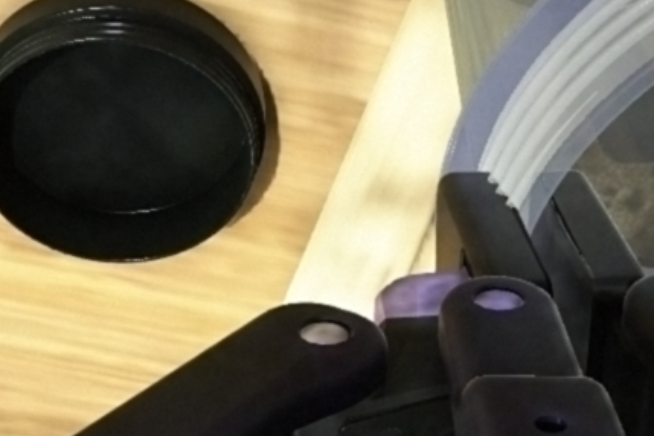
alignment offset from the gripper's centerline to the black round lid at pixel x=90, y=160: 9.0 cm left, 8.0 cm down
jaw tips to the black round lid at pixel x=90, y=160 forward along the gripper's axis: 24.1 cm
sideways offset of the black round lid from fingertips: 9.0 cm left
